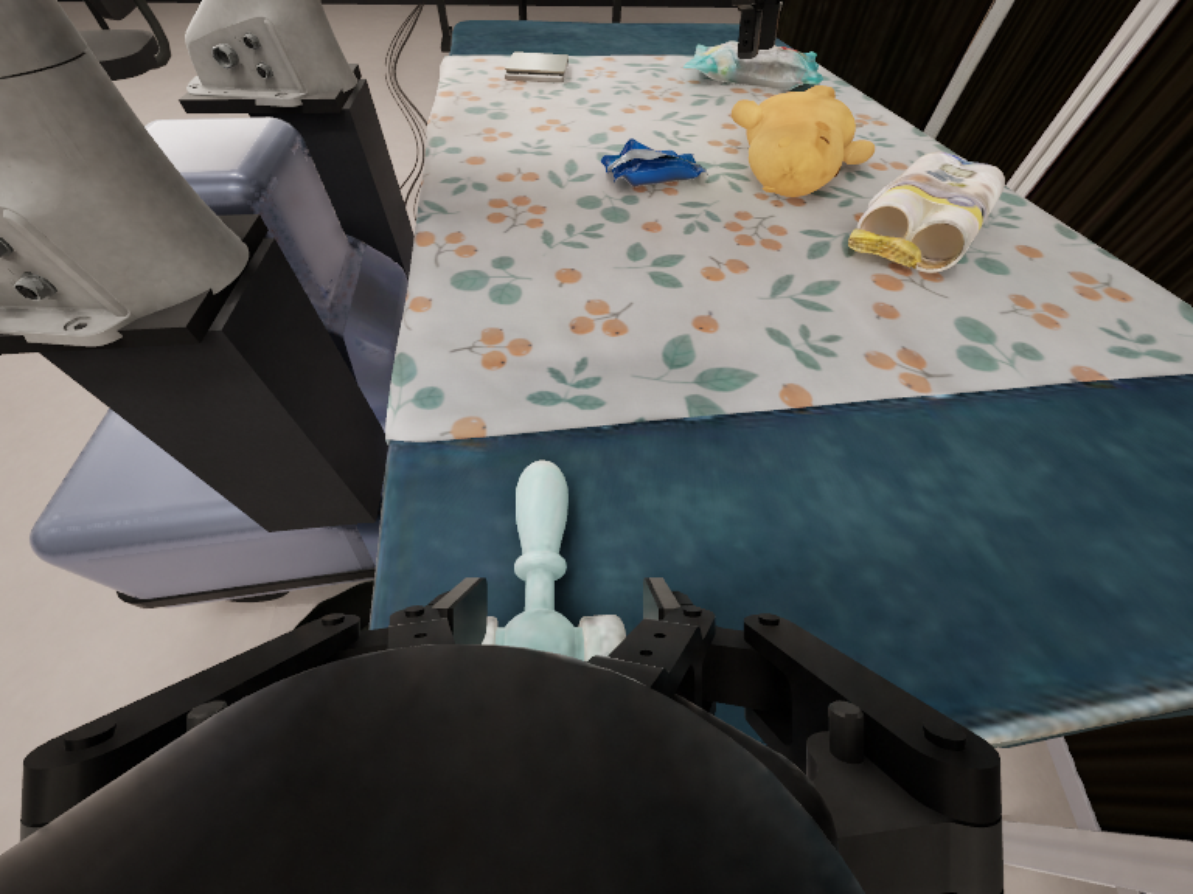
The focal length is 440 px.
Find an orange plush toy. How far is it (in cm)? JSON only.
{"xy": [788, 124], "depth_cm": 50.1}
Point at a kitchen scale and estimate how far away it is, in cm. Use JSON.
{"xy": [522, 65], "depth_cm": 73.3}
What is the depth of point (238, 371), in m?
0.384
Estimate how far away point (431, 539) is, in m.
0.250
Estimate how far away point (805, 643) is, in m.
0.099
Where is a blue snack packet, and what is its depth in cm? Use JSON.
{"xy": [657, 163], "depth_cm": 50.7}
